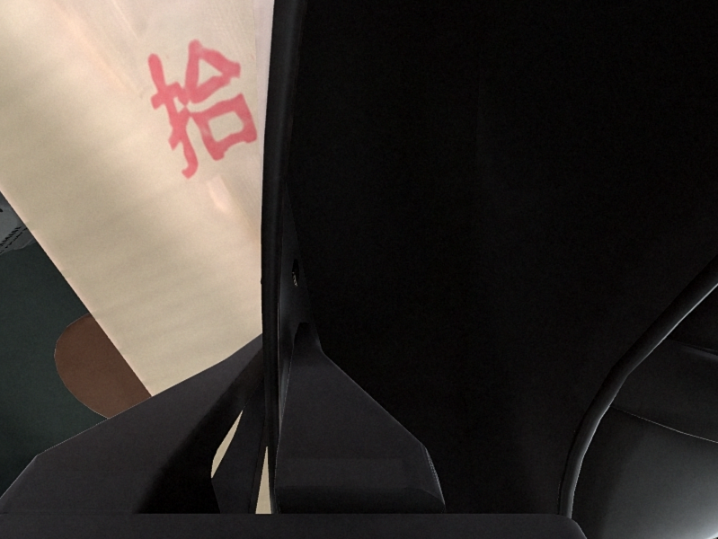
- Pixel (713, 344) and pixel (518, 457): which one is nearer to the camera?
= pixel (713, 344)
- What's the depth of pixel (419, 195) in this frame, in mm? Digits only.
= 179
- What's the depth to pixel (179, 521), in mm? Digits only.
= 32
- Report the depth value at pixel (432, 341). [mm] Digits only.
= 223
